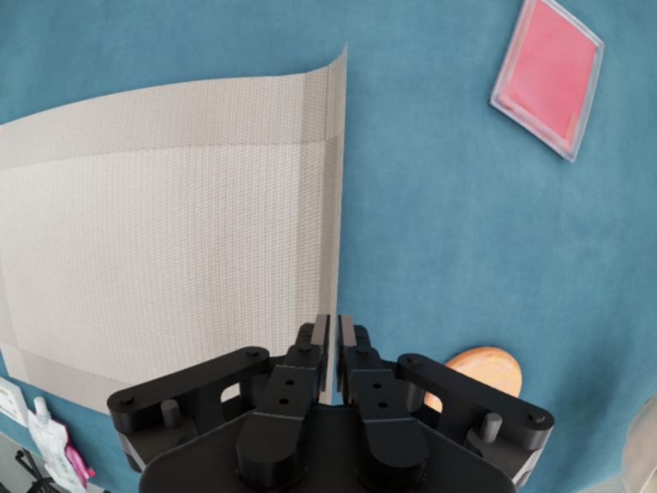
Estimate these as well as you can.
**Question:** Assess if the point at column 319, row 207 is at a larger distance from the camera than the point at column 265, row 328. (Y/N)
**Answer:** N

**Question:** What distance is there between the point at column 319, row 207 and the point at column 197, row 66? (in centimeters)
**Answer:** 14.0

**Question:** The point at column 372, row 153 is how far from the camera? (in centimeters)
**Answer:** 20.6

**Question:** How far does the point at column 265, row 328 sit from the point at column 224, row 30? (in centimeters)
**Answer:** 22.2

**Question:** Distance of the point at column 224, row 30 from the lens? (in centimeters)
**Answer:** 19.1

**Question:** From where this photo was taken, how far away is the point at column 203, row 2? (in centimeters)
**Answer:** 18.6

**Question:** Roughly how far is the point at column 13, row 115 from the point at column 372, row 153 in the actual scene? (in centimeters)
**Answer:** 36.0

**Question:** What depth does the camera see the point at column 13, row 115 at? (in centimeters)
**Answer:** 19.7

